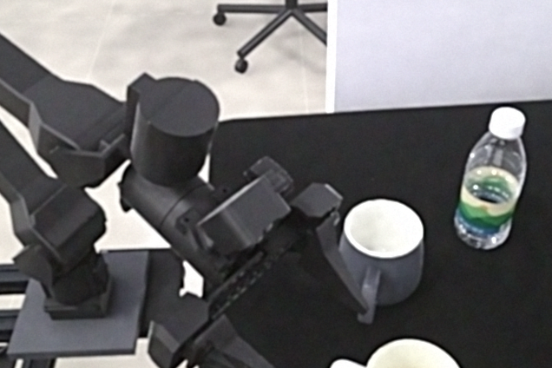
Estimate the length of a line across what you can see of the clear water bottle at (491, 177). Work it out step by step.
Real size ≈ 6.0 cm
Endpoints: (465, 171), (521, 185)
Apparent size = sqrt((521 - 465)^2 + (185 - 171)^2) = 58 px
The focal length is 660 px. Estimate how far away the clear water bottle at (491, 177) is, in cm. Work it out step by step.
Depth = focal length * real size / apparent size = 660 * 6.0 / 58 = 68.3 cm
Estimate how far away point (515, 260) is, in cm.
76.1
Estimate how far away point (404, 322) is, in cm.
70.7
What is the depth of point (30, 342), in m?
0.73
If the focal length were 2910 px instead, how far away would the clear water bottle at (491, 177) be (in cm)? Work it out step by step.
Depth = focal length * real size / apparent size = 2910 * 6.0 / 58 = 301.0 cm
